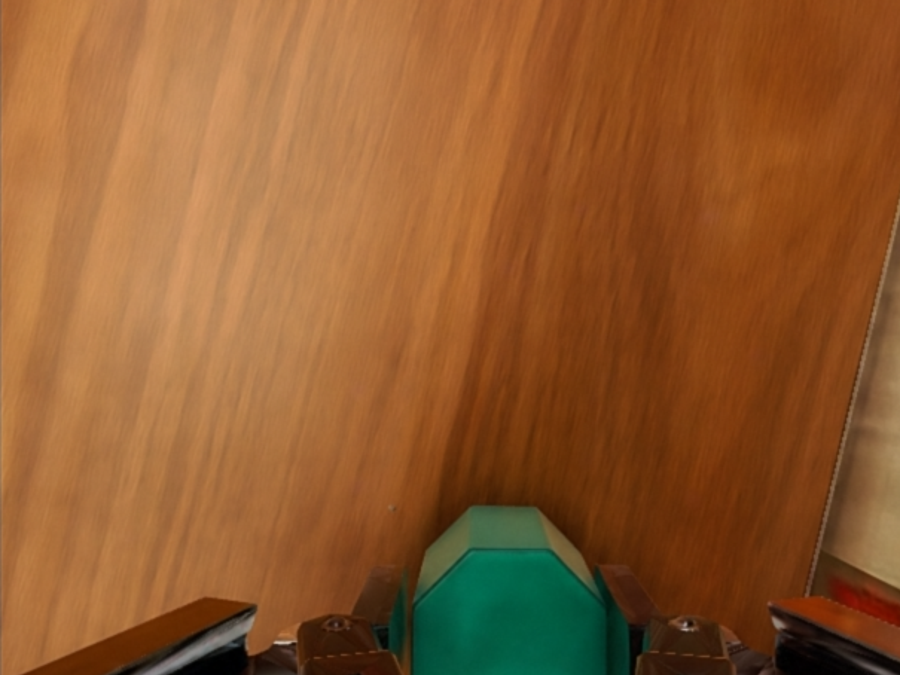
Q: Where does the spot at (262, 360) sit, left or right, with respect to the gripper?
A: left
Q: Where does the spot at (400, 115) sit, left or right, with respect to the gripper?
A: left
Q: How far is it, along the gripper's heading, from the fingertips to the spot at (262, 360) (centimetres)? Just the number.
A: 2.1
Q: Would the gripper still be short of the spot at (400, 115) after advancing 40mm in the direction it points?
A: no
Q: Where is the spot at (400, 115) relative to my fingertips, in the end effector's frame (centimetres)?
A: 2.3 to the left / 11.3 up / 2.1 forward
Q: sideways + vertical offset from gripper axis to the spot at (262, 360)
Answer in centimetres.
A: 5.7 to the left / 5.3 up
